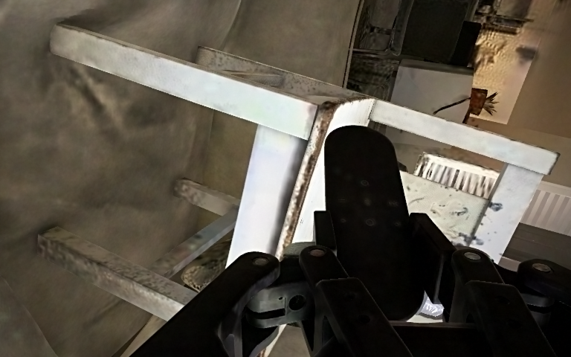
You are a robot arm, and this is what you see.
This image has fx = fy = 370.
Q1. distance from the point at (x=339, y=6) to the white chair at (x=286, y=137)?
A1. Estimated: 437mm.

Q2. Please compare the point at (x=43, y=250) and the white chair at (x=286, y=137) and say which is nearer to the camera.
A2. It's the white chair at (x=286, y=137).

Q3. How much is the distance from the point at (x=365, y=222) to the point at (x=260, y=76)?
A3. approx 358mm

Q4. How much more remote from the camera is the point at (x=339, y=6) than the point at (x=260, y=76)?
A4. It's 164mm deeper.

Q5. Could you estimate how far the point at (x=295, y=163) is from the camera?
A5. That's 313mm.

